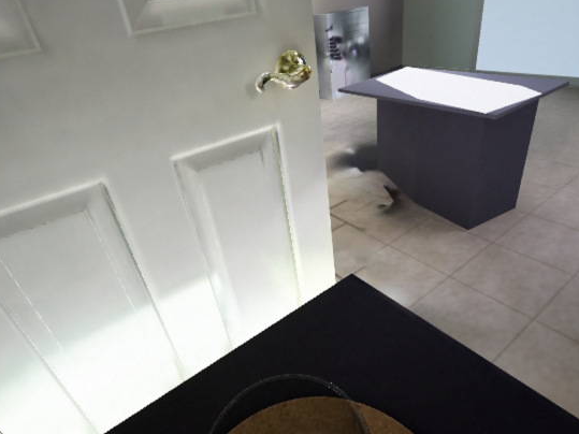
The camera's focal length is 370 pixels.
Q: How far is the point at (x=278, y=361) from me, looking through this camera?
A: roughly 33.0 cm
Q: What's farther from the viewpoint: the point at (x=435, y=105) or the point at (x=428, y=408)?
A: the point at (x=435, y=105)
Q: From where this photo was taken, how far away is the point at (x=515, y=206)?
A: roughly 177.8 cm
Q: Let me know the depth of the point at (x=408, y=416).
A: roughly 27.2 cm
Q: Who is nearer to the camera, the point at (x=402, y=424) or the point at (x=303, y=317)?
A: the point at (x=402, y=424)
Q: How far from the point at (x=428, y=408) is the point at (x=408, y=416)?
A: roughly 1.6 cm
